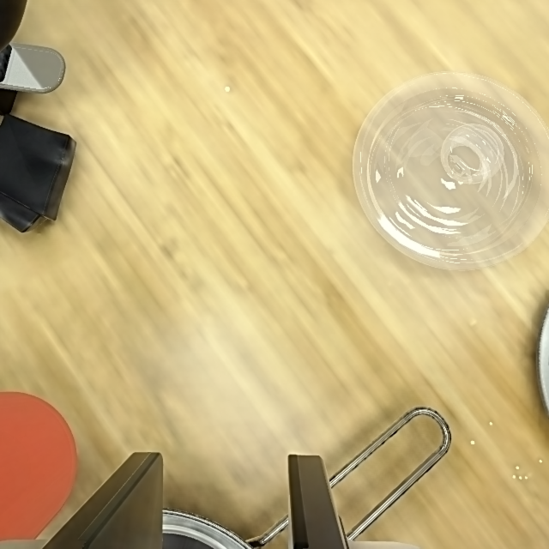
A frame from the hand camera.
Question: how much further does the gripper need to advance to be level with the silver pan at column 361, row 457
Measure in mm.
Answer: 81

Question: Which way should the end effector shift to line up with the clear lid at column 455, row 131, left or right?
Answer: right

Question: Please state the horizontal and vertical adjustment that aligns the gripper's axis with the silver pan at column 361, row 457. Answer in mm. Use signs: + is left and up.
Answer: (-43, -18)

